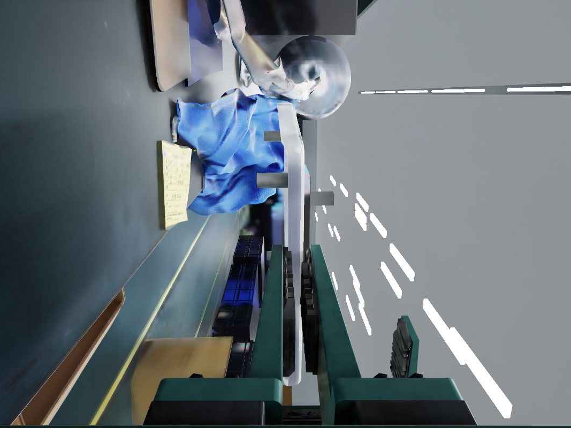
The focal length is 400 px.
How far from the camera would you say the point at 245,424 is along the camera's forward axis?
0.076m

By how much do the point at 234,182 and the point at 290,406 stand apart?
1.951ft

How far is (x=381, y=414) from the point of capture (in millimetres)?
79

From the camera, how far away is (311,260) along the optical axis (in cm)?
14.9

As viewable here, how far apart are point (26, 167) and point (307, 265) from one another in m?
0.182

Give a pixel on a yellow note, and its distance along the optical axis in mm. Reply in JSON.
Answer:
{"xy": [171, 173], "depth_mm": 502}

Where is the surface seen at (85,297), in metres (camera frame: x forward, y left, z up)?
(0.294, 0.148, -0.061)

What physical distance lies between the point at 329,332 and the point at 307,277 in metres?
0.031

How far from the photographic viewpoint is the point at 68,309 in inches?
10.65

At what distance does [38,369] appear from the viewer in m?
0.236

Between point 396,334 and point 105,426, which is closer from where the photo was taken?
point 105,426

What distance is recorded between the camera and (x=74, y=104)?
280mm

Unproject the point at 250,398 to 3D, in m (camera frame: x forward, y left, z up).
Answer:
(0.082, 0.007, -0.038)

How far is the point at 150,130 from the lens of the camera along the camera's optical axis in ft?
1.461

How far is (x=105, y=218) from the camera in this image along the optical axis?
12.95 inches

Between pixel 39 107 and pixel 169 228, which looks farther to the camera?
pixel 169 228

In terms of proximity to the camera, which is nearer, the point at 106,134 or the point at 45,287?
the point at 45,287

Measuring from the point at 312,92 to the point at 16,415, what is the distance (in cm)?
118.1
